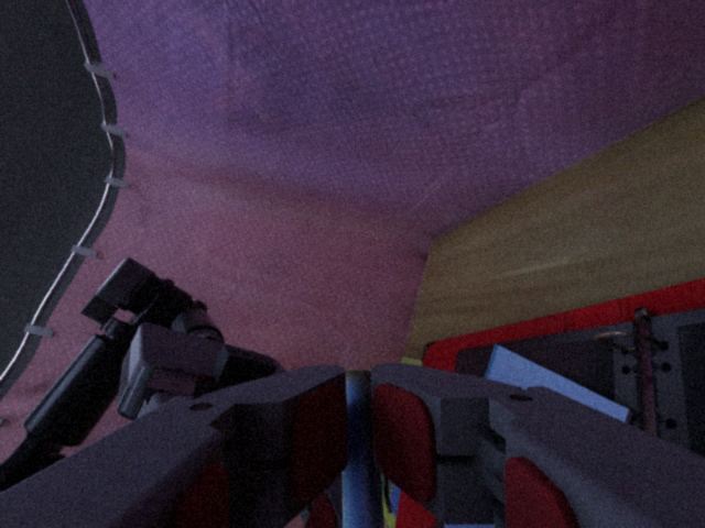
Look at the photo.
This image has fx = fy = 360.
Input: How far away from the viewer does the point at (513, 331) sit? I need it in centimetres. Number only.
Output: 35.3
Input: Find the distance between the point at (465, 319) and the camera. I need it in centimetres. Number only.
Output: 46.4
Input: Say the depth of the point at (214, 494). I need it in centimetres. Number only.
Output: 6.7
